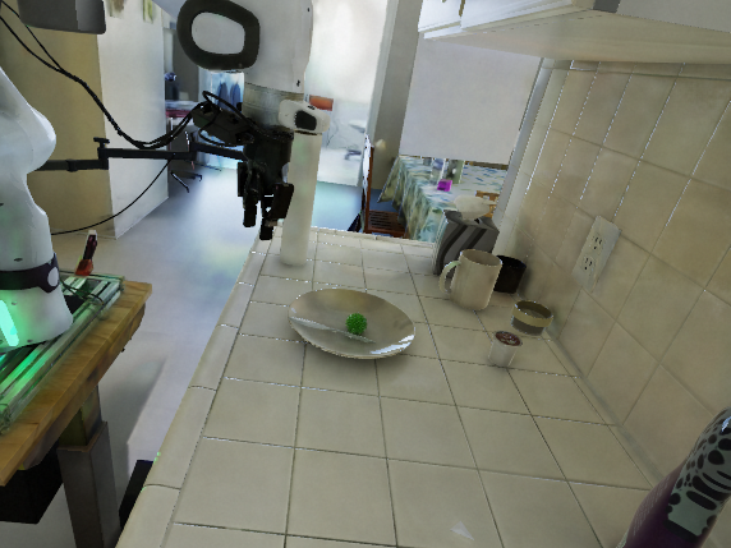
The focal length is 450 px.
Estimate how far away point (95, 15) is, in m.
0.187
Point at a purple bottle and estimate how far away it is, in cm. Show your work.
Position in the image: (690, 516)
Opposite edges: (653, 487), (712, 527)
Span in the image = sqrt((712 - 653)**2 + (527 - 487)**2) = 71 px
Physical span ~ 6.0 cm
Depth = focal length * physical span / span in the image = 450 * 6.0 / 71 = 38.0 cm
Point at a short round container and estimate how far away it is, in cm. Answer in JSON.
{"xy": [528, 319], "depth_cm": 83.9}
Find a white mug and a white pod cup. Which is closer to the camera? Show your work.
White mug: at (469, 266), depth ~ 88.2 cm
White pod cup: at (499, 350), depth ~ 73.6 cm
Compare the depths: 73.6 < 88.2
Closer to the camera: white pod cup
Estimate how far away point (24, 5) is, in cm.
17.7
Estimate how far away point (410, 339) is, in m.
0.734
